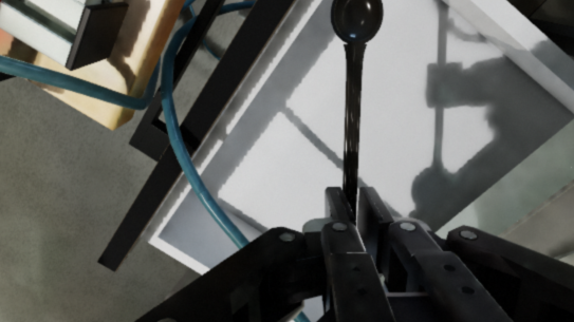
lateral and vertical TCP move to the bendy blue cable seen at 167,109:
4.3 in left / 1.1 in up
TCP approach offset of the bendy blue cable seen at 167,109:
4.0 in
